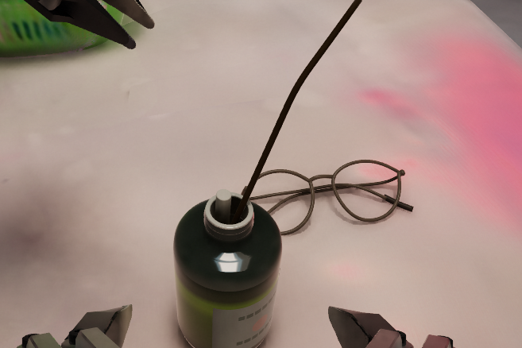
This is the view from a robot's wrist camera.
<question>In the picture from the camera on the wrist, what's the up/down difference between the pale grey-green stick at (221,210) and the gripper's direction line? Measure in cm. Leave out the unit. Use signs: + is up.</question>
<answer>+4.1</answer>
<question>What vertical jog, in the tool frame, puts the fingertips in line with the eyeglasses at (359,186)? Measure in cm. Leave out the unit. Positive means up.</question>
<answer>+4.5</answer>
<question>What move in the gripper's own frame would carry the fingertips to the spot at (241,342)? Measure in cm. Leave out the unit. Positive means right and up and forward.</question>
<answer>(+0.8, -3.5, +5.2)</answer>
<question>Which ways, and how much each, should the gripper shift so its fingertips land on the spot at (70,25)? Measure in cm. Leave out the unit. Use signs: + is right and up and forward.</question>
<answer>(-16.4, +21.2, +29.3)</answer>
<question>Is the eyeglasses at (359,186) on the gripper's right or left side?</question>
<answer>right</answer>
<question>Is the spot at (204,347) located on the left relative to the gripper in this image?</question>
<answer>yep</answer>
<question>Project the fingertip-to-pale grey-green stick at (221,210) vector onto the approach axis: how long is it? Measure in cm. Leave out the unit.</question>
<answer>2.3</answer>
<question>How much more forward travel do the fingers need to be level with the eyeglasses at (359,186)? Measure in cm. Leave out the unit.</question>
<answer>16.3</answer>
